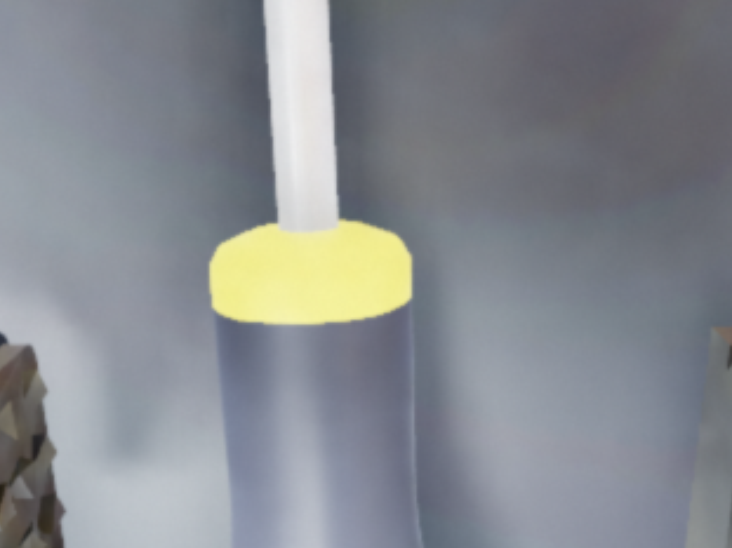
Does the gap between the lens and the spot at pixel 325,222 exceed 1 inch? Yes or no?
Yes.
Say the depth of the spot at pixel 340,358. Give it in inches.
2.5 inches.
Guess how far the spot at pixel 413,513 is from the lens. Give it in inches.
2.9 inches.
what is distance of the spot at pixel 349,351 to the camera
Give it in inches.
2.5 inches.
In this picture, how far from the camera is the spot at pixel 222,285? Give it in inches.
2.6 inches.
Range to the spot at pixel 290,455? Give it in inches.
2.6 inches.
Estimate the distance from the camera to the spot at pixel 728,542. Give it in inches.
2.5 inches.
